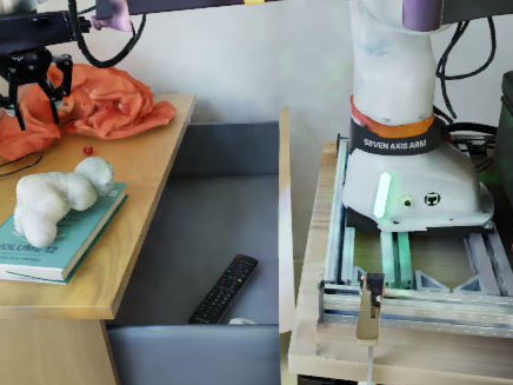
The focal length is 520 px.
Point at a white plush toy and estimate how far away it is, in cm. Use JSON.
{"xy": [98, 173], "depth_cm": 83.3}
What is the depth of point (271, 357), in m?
0.744
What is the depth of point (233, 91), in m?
1.436
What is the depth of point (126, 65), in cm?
142.4
